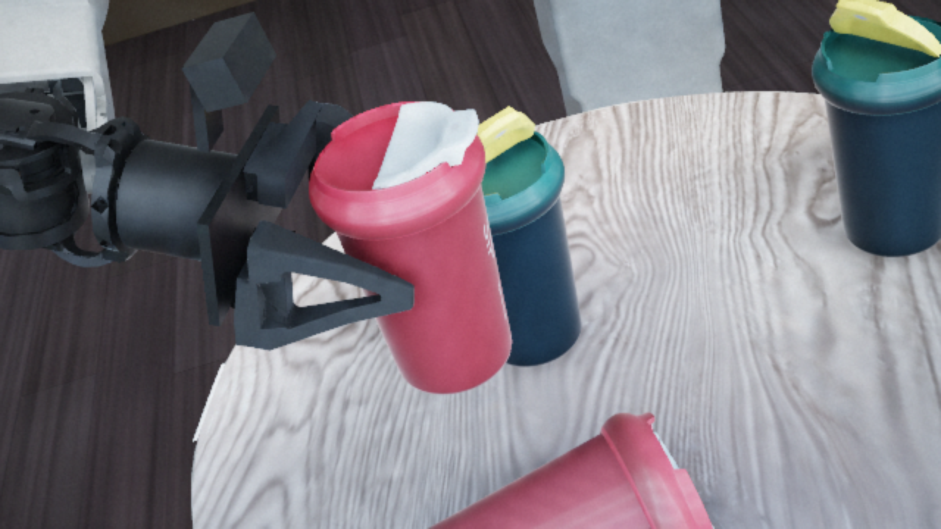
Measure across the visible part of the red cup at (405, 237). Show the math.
True size ≈ 15.1 cm
Edge pixels: (387, 104), (428, 393)
Size in the image = √((428 - 387)² + (393 - 104)²) = 292 px
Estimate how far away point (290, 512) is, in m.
0.71
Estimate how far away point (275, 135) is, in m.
0.61
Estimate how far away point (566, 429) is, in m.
0.71
